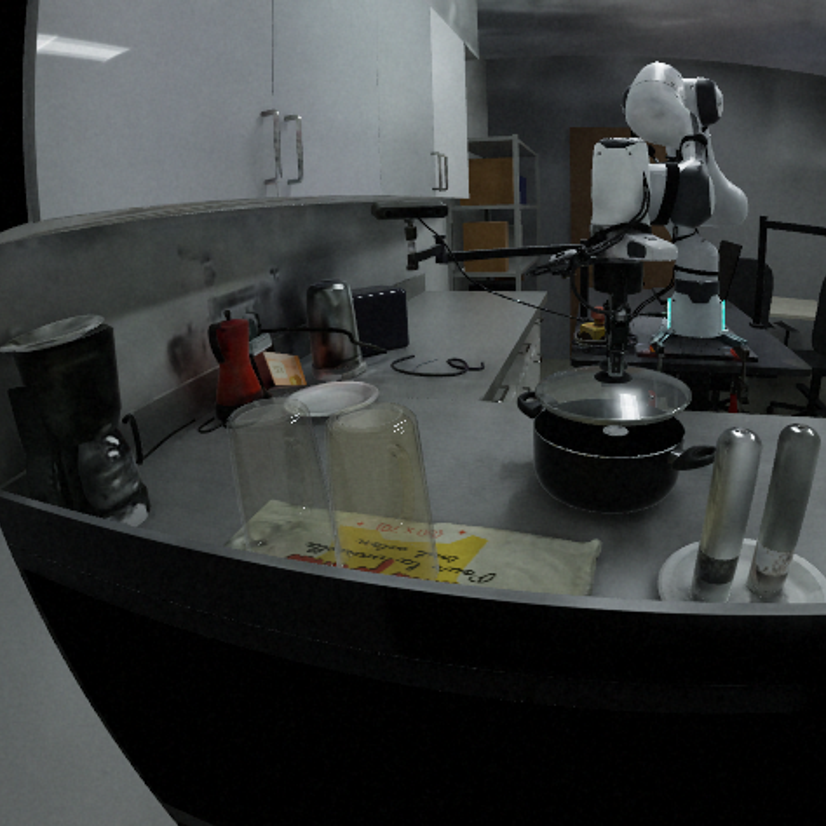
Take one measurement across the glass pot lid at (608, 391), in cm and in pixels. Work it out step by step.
Real size ≈ 24.0 cm
Edges: (536, 386), (691, 397)
Apparent size = √((691 - 536)² + (397 - 386)²) = 155 px
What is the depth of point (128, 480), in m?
0.785
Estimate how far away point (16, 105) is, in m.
0.413
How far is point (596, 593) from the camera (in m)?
0.644
